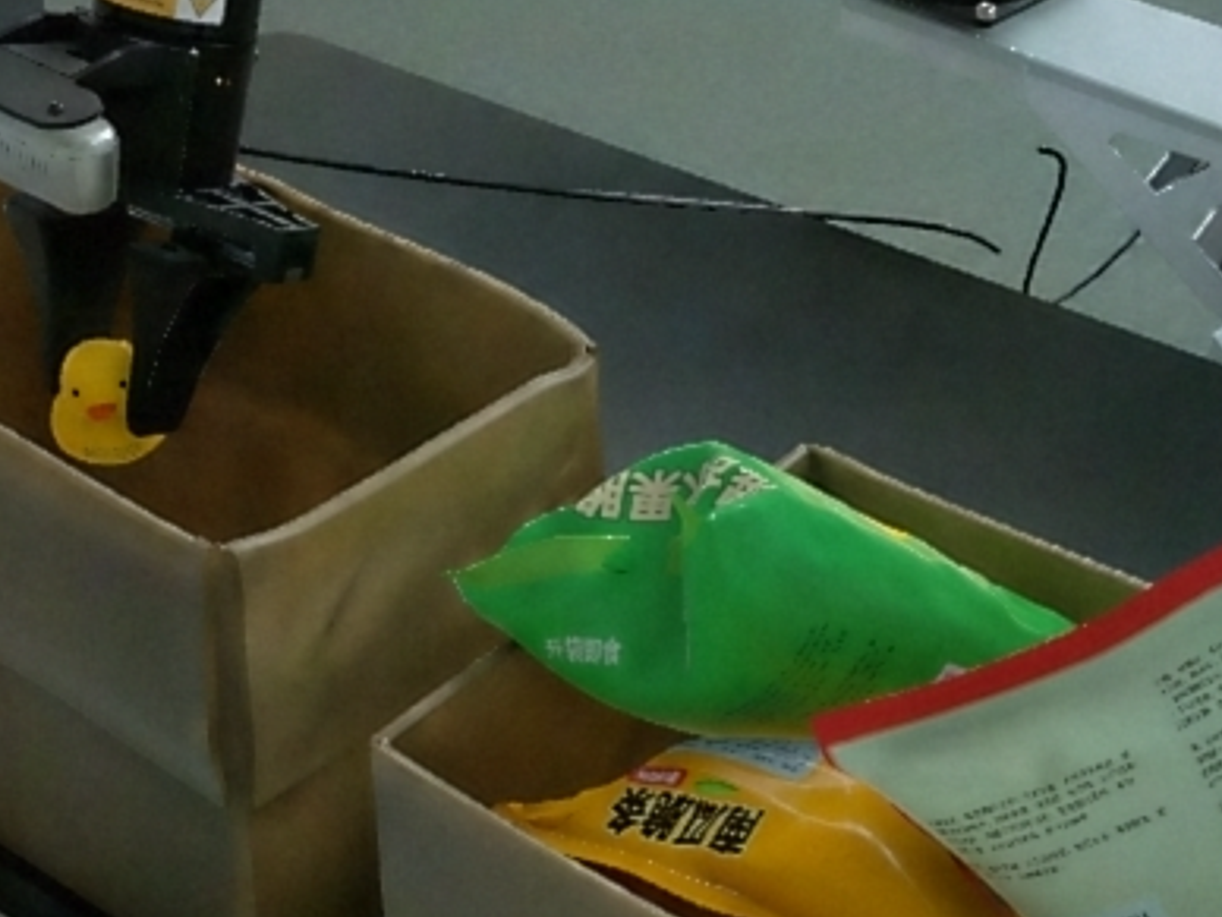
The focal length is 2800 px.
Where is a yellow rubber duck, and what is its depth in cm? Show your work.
Pixel: (105, 439)
Edges: (76, 347), (118, 462)
Apparent span = sqrt((118 - 76)**2 + (462 - 347)**2) = 122 px
Real span ~ 4.4 cm
Distance from the camera = focal length * real span / apparent span = 2800 * 4.4 / 122 = 101.0 cm
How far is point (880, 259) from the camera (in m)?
1.35
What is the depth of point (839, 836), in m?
0.75
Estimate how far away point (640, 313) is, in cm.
130.8
